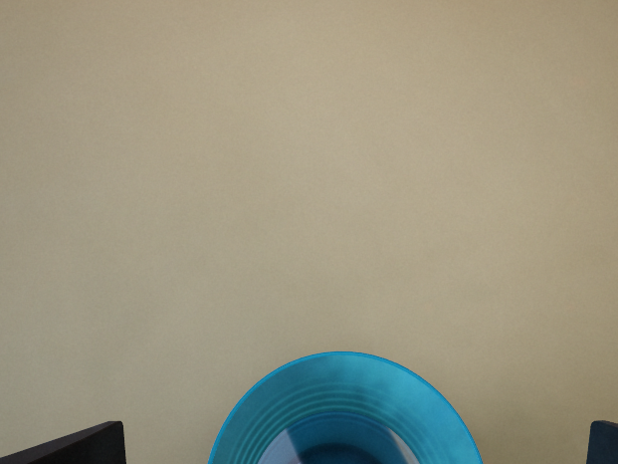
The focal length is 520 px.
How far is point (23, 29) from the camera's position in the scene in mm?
383

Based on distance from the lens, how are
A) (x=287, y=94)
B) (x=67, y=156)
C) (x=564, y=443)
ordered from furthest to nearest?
1. (x=287, y=94)
2. (x=67, y=156)
3. (x=564, y=443)

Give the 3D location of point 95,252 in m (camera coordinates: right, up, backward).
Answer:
(-0.114, -0.011, -0.279)

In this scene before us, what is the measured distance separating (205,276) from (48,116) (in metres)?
0.16

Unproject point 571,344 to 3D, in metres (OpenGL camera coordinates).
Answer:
(0.125, -0.053, -0.249)

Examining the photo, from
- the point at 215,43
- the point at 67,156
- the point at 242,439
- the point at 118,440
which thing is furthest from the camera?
the point at 215,43

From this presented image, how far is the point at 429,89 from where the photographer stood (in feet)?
1.13

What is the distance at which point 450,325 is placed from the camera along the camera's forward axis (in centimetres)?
25.4

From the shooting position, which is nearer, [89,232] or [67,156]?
[89,232]

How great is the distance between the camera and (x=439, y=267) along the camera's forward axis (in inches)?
10.71

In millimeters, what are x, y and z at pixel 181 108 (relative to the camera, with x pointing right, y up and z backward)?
(-82, 80, -337)

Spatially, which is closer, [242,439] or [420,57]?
[242,439]

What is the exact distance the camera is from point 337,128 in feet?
1.07

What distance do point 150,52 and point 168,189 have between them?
0.410ft

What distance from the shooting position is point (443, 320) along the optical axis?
0.26 meters

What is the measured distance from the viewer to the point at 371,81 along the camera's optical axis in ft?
1.15

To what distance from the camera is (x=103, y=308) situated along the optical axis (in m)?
0.26

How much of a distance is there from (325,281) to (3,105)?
24.4 cm

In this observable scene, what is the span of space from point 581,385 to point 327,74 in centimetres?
23.9

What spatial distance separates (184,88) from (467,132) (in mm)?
185

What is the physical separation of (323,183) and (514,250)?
11.0cm

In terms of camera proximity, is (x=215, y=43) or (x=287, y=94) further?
(x=215, y=43)

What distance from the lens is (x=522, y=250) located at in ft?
0.91
